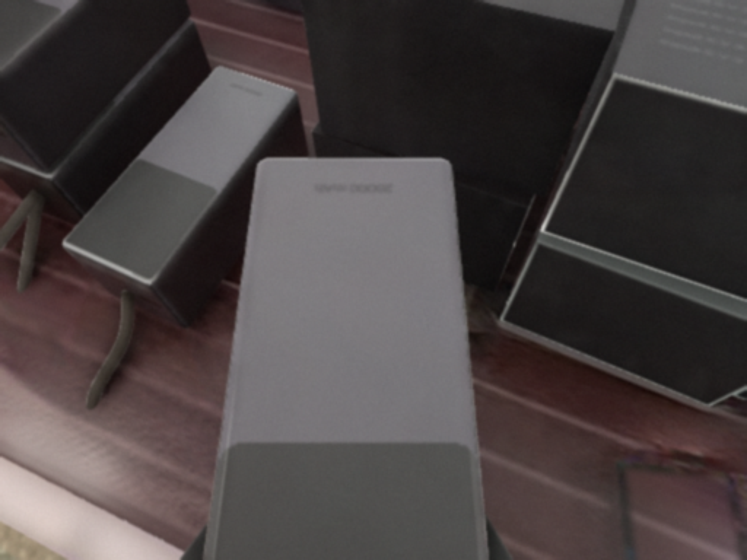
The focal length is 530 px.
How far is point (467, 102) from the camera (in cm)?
18.4
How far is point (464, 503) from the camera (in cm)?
9.6
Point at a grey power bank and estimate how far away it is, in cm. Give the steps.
Pixel: (323, 406)
Edge pixels: (230, 359), (469, 359)
Size in the image = 469 − 230 = 239 px
Actual size ≈ 5.0 cm
Distance = focal length × actual size ÷ size in the image = 530 × 5.0 ÷ 239 = 11.1 cm
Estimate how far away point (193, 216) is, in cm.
23.8
